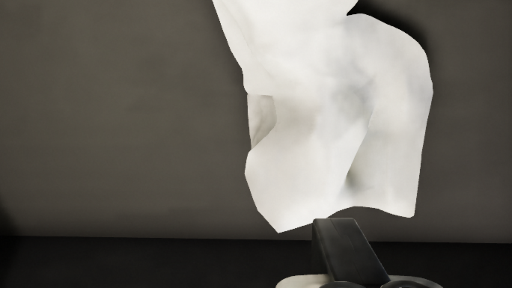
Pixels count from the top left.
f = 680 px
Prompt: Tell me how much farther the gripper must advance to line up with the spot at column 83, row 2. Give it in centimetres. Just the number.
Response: 19.3

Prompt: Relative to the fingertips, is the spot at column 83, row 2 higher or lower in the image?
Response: higher

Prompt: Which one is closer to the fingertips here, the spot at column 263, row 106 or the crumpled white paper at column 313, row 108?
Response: crumpled white paper

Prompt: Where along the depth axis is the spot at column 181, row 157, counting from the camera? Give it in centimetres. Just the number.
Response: 40.3

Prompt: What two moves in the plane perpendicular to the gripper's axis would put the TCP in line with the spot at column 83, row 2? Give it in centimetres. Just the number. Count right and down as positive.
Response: -9.5, -4.6

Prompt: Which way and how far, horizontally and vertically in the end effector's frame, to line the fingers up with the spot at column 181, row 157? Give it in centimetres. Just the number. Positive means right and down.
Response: -4.7, 4.8

